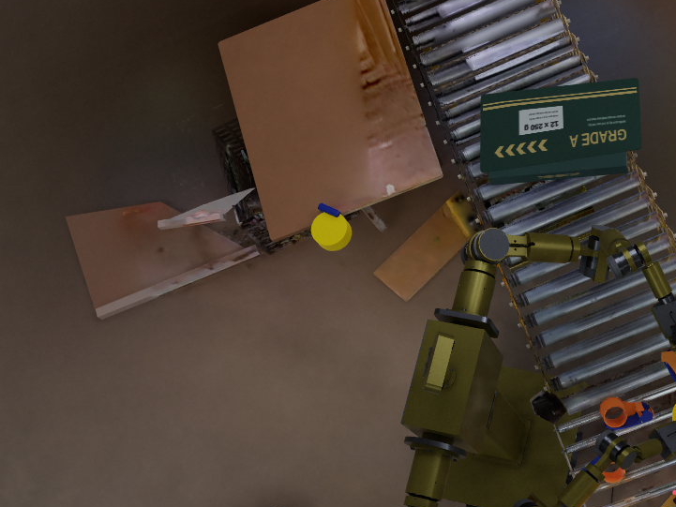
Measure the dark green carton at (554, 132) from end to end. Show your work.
Actual size ≈ 51.1 cm
Edge pixels: (480, 139), (641, 124)
Size in pixels = √((641 - 480)² + (139 - 124)²) = 162 px
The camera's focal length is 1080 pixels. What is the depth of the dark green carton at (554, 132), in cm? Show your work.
Depth = focal length × actual size / size in pixels = 1080 × 51.1 / 162 = 340.7 cm
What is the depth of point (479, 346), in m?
2.904
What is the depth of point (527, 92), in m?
3.477
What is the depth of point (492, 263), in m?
3.036
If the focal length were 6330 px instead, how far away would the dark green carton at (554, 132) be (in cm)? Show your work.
Depth = focal length × actual size / size in pixels = 6330 × 51.1 / 162 = 1996.7 cm
